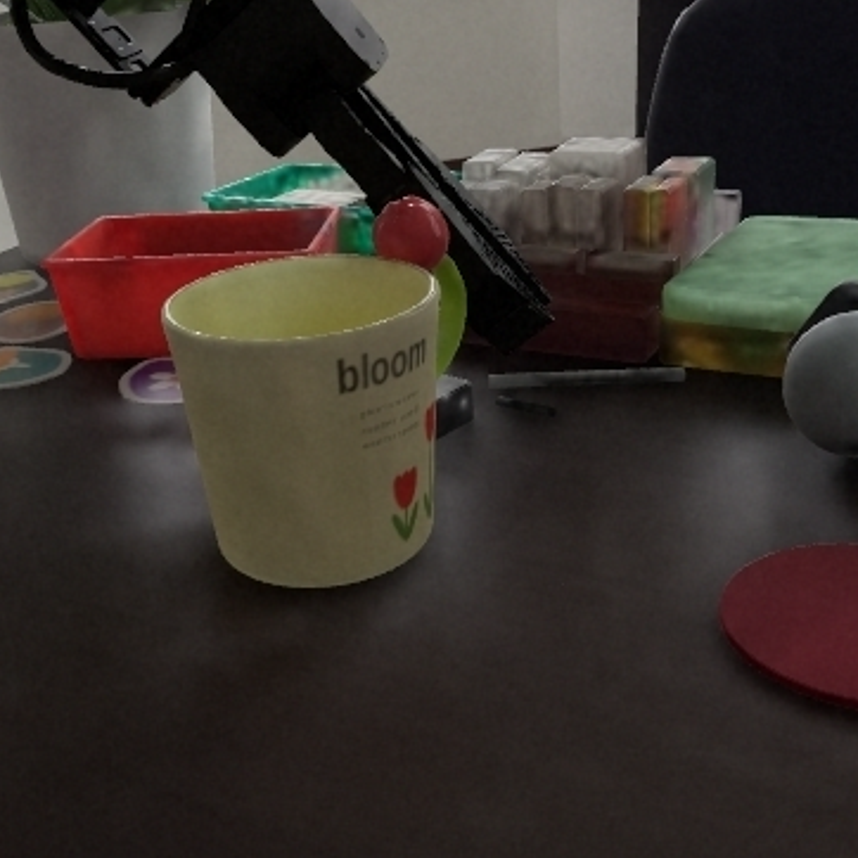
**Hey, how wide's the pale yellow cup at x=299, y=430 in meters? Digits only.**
0.088

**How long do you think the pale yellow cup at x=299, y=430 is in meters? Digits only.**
0.125

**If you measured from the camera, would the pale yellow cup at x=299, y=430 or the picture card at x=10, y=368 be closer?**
pale yellow cup

